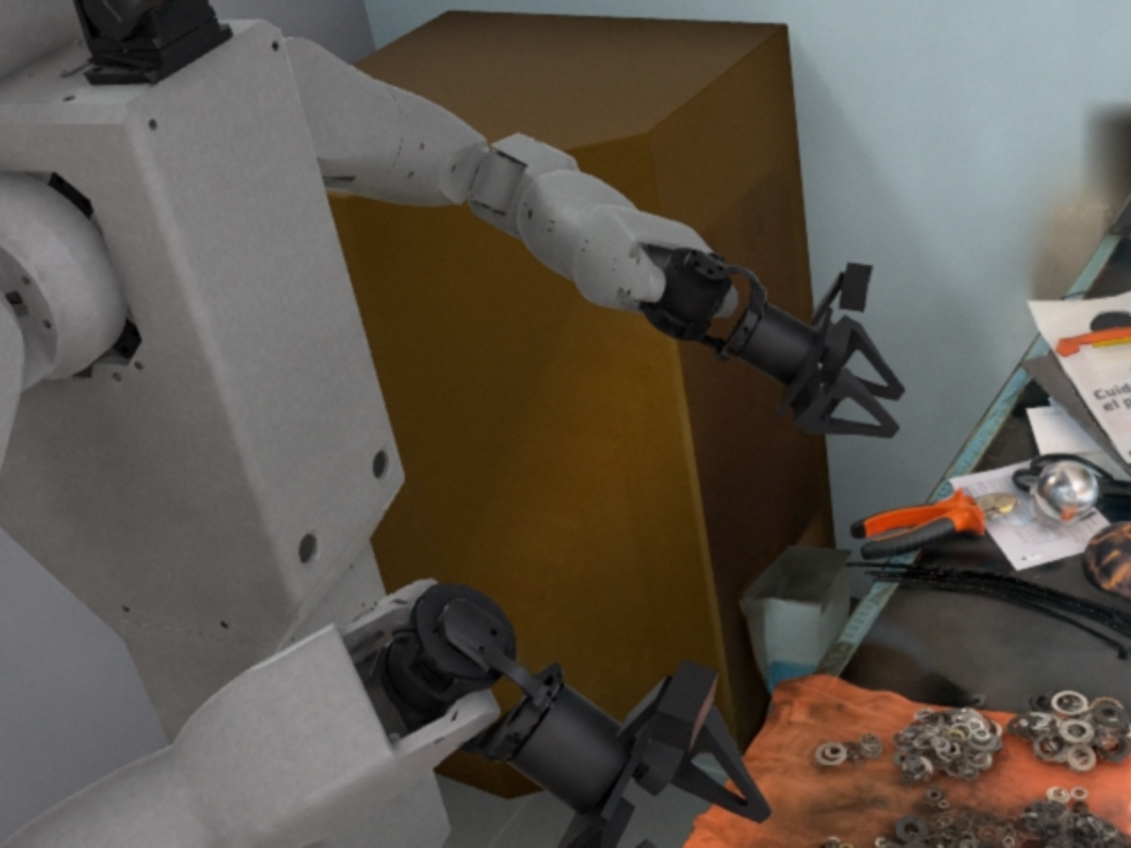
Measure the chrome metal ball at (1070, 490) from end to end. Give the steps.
Real size ≈ 5.6 cm
Opposite edges: (1036, 490), (1099, 490)
Size in pixels = 1099 - 1036 = 63 px
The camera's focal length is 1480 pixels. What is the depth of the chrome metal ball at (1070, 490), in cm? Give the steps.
Depth = focal length * real size / size in pixels = 1480 * 5.6 / 63 = 131.6 cm
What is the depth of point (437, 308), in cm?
212.3
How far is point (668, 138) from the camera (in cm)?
210.0
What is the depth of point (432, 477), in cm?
226.6
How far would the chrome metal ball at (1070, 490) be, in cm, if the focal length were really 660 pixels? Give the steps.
Depth = focal length * real size / size in pixels = 660 * 5.6 / 63 = 58.7 cm
